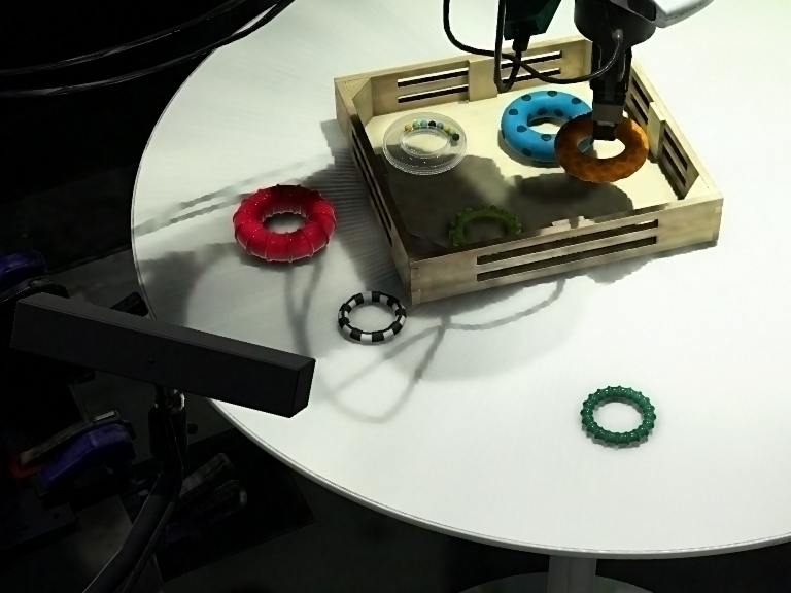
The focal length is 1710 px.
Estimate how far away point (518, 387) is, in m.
1.471
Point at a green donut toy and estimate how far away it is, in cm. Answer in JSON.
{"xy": [482, 211], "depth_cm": 161.6}
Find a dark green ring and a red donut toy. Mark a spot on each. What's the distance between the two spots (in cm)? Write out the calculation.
Dark green ring: pixel (648, 424), depth ≈ 142.9 cm
Red donut toy: pixel (266, 203), depth ≈ 160.3 cm
Gap in the image plane ≈ 39.8 cm
Depth gap = 160.3 - 142.9 = 17.4 cm
Straight-line distance = √(gap in the image plane² + depth gap²) = √(39.8² + 17.4²) = 43.4 cm
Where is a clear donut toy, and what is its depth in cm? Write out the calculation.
Location: (442, 161)
Edges: (383, 143), (467, 143)
Size in pixels = 467 - 383 = 84 px
Real size ≈ 8.2 cm
Distance = focal length × real size / size in pixels = 1710 × 8.2 / 84 = 166.9 cm
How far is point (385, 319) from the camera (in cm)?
152.7
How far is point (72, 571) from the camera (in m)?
1.355
